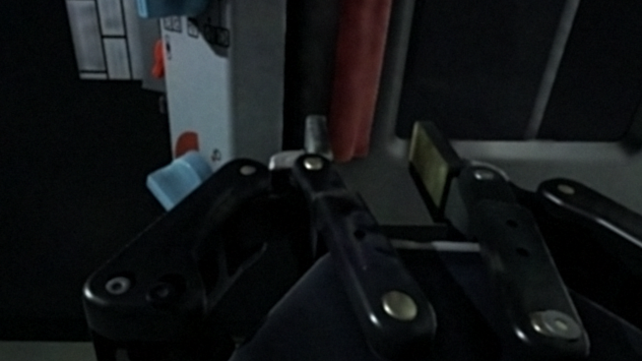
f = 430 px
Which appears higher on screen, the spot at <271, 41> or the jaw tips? The spot at <271, 41>
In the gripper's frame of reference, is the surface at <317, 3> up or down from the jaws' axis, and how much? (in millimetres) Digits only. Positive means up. 40
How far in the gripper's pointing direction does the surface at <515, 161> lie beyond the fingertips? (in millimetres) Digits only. 81
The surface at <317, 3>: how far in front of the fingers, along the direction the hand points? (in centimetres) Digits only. 7.5
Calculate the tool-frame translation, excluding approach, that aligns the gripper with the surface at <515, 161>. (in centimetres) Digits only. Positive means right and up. (10.7, -5.4)
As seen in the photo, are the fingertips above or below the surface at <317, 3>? Below
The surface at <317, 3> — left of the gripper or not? Yes
